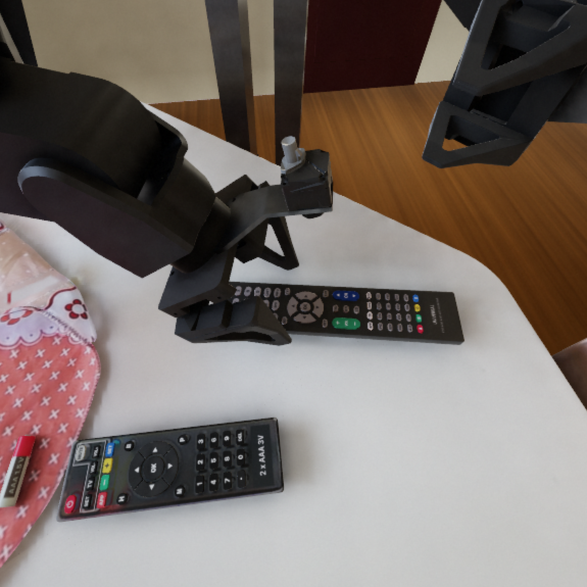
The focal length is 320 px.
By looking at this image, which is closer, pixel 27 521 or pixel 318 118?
pixel 27 521

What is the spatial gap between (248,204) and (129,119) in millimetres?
78

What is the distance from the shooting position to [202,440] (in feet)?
0.743

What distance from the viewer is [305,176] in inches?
6.46

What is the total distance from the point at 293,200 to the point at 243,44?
1.497ft

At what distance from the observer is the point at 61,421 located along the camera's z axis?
0.248m

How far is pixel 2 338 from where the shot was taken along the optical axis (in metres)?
0.269

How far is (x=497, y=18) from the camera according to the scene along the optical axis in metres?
0.180

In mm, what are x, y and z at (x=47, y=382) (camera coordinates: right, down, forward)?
(-202, 72, 261)

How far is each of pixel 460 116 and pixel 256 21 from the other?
194.4cm

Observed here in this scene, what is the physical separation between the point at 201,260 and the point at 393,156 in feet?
5.670

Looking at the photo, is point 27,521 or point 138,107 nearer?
point 138,107

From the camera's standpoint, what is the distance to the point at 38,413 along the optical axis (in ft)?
0.819

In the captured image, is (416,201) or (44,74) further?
(416,201)

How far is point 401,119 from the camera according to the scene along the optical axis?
1859mm

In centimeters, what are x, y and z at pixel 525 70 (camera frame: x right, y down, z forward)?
(11.5, -11.1, 16.0)

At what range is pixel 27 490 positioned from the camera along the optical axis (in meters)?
0.224
